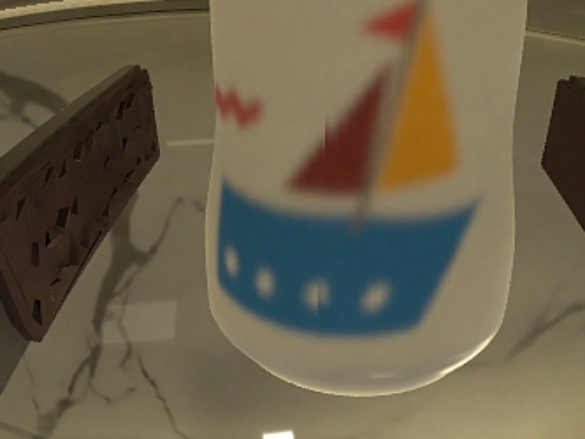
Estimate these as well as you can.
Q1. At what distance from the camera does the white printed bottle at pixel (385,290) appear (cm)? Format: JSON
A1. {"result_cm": 6.5}

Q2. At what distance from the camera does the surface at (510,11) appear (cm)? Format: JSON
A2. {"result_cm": 6.1}

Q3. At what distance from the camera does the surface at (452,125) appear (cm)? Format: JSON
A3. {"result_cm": 6.2}

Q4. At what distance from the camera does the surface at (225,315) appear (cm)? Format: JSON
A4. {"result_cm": 8.0}

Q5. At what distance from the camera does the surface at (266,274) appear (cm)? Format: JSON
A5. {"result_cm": 7.0}

